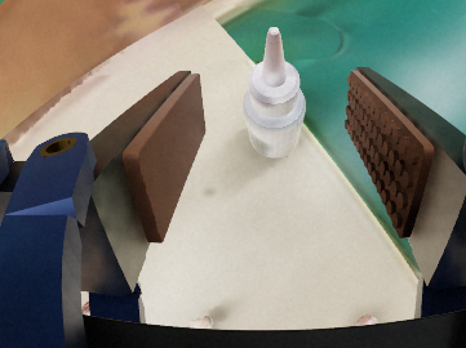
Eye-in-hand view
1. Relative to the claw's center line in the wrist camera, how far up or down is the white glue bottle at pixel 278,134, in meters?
0.018 down
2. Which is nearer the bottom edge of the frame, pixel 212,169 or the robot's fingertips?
pixel 212,169
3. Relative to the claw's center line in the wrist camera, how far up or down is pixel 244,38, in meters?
0.008 up
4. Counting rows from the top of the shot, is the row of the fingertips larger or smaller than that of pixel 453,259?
smaller
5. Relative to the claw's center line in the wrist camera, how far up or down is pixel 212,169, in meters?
0.048 down
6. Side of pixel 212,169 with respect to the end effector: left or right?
left
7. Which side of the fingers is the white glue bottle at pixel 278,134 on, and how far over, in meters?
0.002 to the right
